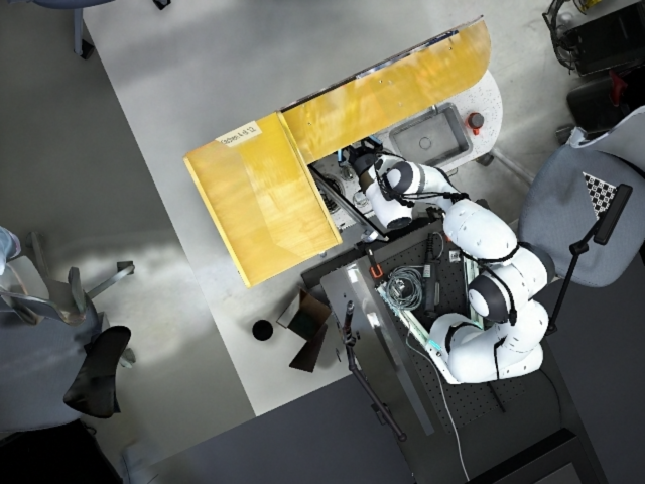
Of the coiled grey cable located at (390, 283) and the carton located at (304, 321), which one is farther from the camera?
The carton.
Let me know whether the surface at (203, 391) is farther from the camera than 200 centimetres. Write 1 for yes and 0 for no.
1
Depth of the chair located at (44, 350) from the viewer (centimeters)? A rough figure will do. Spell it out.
Two hundred twenty-two centimetres.
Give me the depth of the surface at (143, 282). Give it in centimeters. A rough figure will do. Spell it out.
Two hundred eighty-two centimetres.
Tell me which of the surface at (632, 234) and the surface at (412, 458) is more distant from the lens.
The surface at (632, 234).
